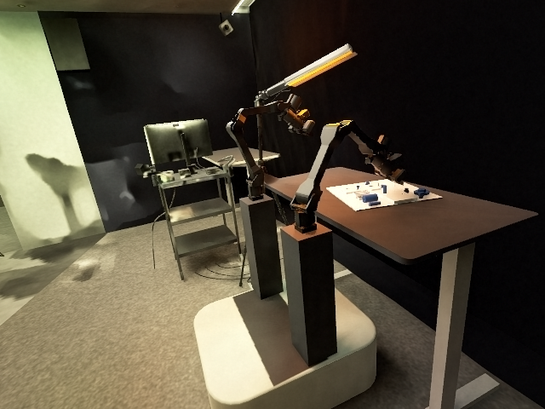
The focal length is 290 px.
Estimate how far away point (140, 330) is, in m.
1.89
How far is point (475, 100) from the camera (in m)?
1.44
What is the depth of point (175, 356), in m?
1.65
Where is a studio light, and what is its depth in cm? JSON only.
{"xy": [341, 57], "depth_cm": 136.5}
